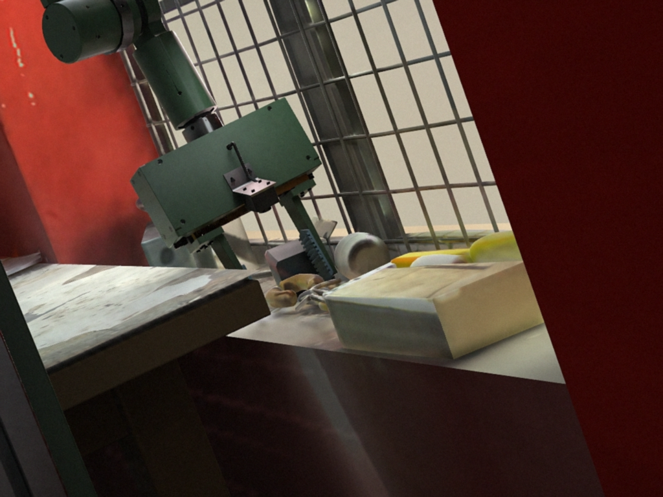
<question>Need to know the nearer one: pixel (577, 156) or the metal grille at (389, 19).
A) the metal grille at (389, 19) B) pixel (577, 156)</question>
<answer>B</answer>
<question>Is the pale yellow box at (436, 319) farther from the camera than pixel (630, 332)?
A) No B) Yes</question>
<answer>B</answer>
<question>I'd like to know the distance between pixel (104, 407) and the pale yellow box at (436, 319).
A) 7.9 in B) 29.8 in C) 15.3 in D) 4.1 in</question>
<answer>C</answer>
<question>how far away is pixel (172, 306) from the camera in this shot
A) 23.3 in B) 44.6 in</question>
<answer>B</answer>
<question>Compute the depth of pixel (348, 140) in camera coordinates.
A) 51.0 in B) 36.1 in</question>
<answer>A</answer>
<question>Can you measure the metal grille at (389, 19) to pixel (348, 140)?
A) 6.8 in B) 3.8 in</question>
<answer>A</answer>
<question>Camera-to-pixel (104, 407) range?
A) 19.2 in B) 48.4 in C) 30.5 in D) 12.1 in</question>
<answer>B</answer>
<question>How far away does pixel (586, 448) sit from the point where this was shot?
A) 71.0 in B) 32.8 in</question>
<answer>B</answer>
